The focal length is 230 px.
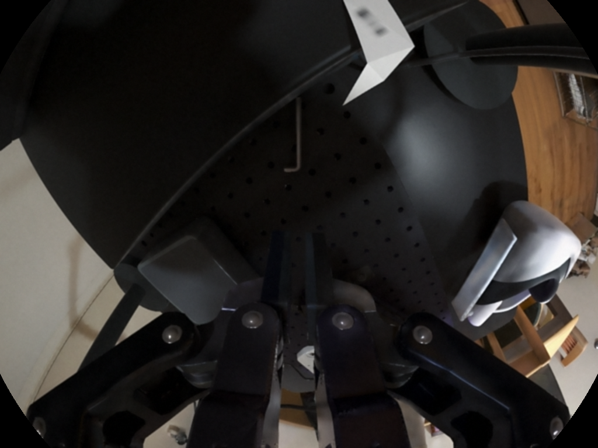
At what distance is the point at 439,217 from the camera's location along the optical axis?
0.219 metres

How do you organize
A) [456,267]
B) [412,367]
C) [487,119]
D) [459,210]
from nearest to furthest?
[412,367], [487,119], [459,210], [456,267]

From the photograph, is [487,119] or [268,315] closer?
[268,315]

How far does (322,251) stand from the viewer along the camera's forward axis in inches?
3.02

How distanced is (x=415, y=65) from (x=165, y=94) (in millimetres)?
181

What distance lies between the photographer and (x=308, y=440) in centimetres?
112.5

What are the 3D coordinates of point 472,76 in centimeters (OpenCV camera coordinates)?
(14.7, -12.5, 12.7)

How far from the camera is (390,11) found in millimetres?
61

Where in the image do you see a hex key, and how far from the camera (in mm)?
(299, 143), 176 mm

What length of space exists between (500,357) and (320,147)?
662 millimetres

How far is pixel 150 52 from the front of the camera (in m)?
0.082

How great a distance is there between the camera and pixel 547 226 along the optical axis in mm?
132

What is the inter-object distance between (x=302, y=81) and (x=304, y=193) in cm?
11.8

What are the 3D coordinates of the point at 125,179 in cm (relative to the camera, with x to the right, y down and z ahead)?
(-11.8, -3.0, 12.4)

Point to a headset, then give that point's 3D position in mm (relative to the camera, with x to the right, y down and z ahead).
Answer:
(522, 270), at (227, 47, 152)

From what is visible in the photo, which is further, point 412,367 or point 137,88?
point 137,88

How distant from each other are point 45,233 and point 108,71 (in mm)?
1083

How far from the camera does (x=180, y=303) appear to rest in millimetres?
250

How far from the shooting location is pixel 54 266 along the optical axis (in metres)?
0.548
